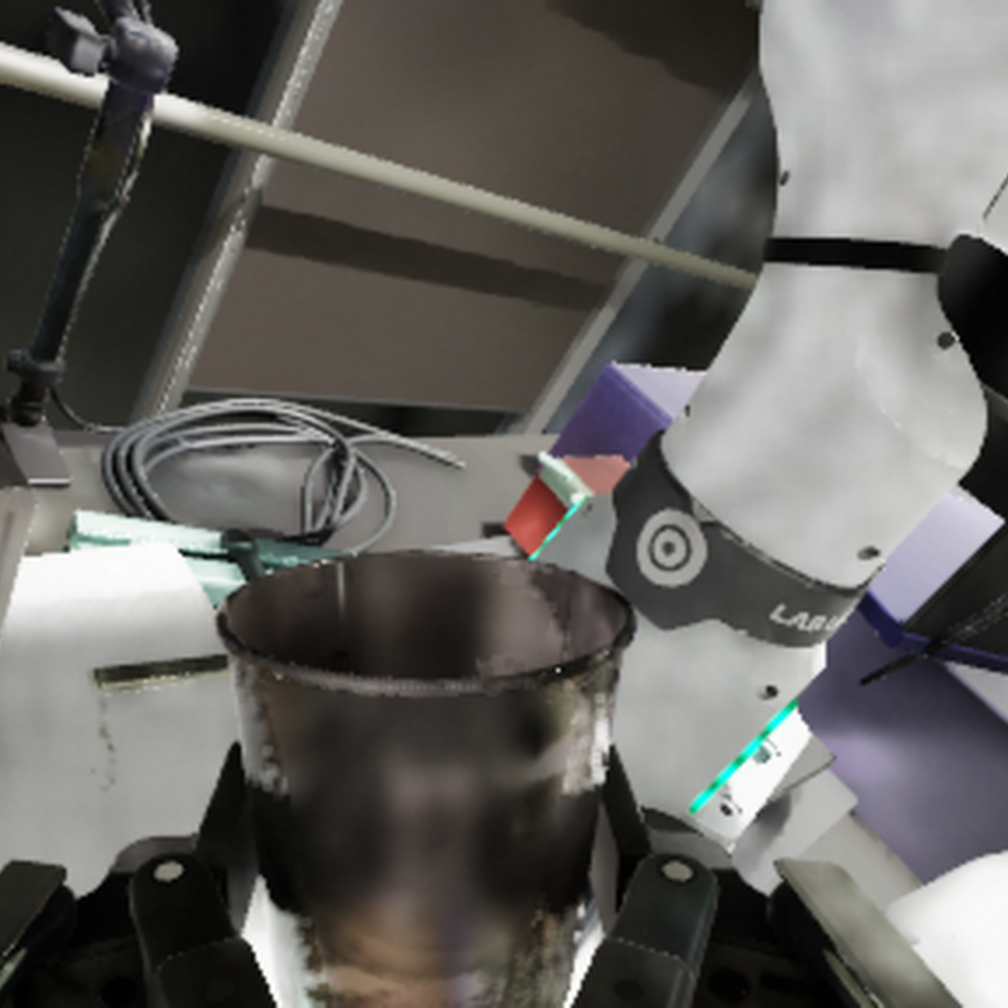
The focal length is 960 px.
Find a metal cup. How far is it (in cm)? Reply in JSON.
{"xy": [365, 687], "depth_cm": 13.3}
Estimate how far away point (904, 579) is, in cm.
64.5
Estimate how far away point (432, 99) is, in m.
1.47
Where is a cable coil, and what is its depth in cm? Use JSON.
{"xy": [152, 509], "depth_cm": 54.2}
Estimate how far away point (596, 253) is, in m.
1.95
